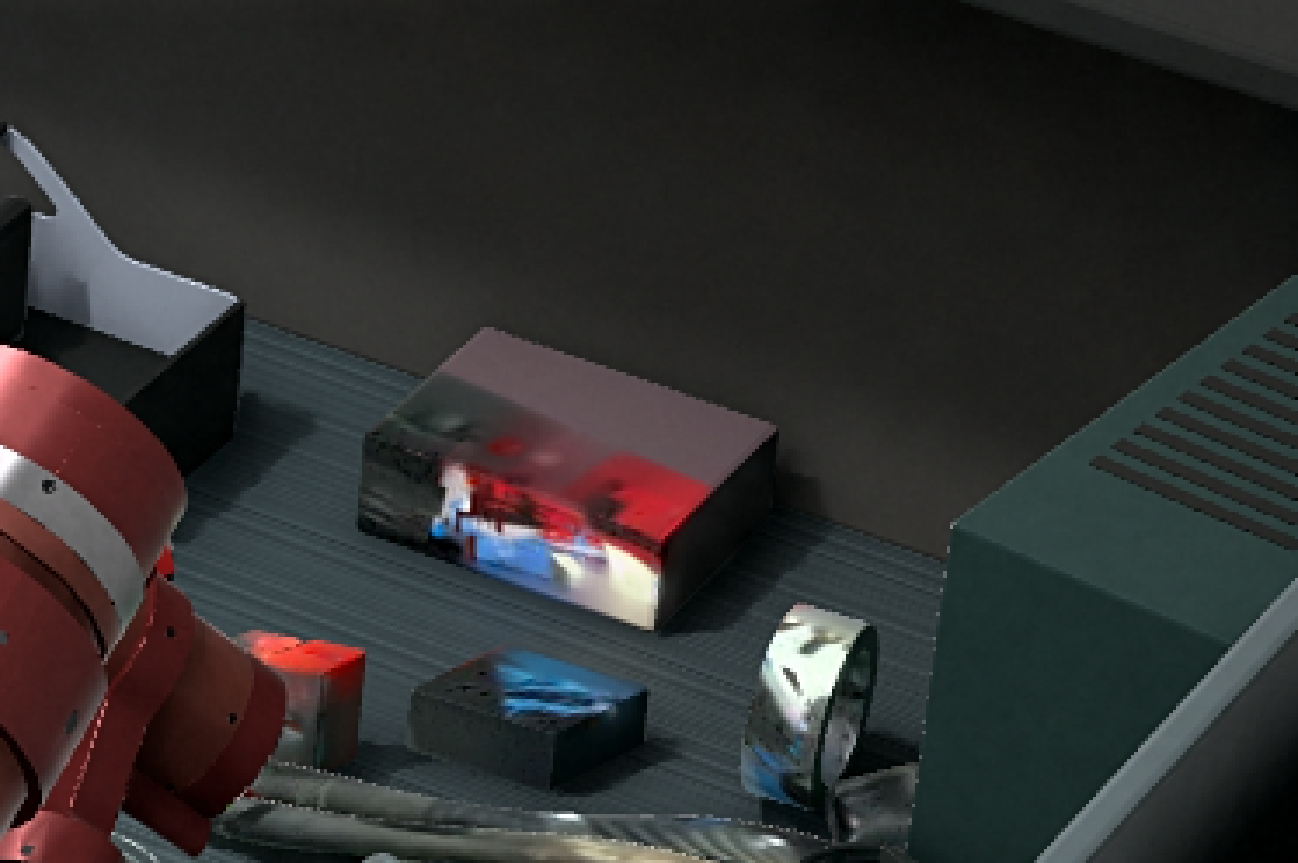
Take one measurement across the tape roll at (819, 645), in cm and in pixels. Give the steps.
Physical size ≈ 7.2 cm
Edge pixels: (782, 803), (837, 612)
Size in pixels = √((837 - 782)² + (803 - 612)²) = 199 px
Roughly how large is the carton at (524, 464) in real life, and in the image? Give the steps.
Physical size ≈ 14.6 cm
Edge pixels: (386, 416), (747, 541)
Size in pixels = √((747 - 386)² + (541 - 416)²) = 382 px
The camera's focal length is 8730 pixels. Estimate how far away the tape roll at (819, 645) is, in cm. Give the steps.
Distance from the camera = focal length · physical size / size in pixels = 8730 · 7.2 / 199 = 315.9 cm
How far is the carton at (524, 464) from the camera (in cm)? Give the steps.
Distance from the camera = focal length · physical size / size in pixels = 8730 · 14.6 / 382 = 333.7 cm
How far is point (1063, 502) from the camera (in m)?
2.841
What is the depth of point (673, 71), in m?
3.314
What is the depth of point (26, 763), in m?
2.329
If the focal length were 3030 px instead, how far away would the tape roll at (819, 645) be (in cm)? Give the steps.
Distance from the camera = focal length · physical size / size in pixels = 3030 · 7.2 / 199 = 109.6 cm
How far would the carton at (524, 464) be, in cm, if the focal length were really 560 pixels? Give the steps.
Distance from the camera = focal length · physical size / size in pixels = 560 · 14.6 / 382 = 21.4 cm
